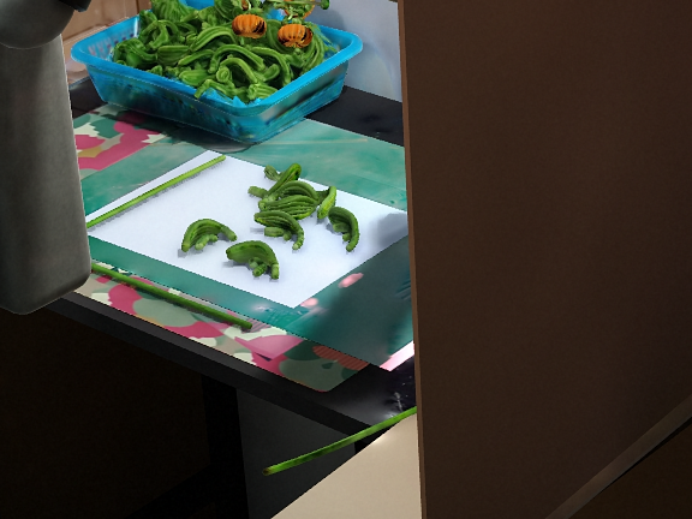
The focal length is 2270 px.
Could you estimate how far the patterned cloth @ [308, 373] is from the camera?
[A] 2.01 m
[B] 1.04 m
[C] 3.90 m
A

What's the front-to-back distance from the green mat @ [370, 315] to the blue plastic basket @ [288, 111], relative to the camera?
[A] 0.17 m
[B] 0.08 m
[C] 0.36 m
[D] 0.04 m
C

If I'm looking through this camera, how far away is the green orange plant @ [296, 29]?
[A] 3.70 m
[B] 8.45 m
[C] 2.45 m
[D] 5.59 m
C

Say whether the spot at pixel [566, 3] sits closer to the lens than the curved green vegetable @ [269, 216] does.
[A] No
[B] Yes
B

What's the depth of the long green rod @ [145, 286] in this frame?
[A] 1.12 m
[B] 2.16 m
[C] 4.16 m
B

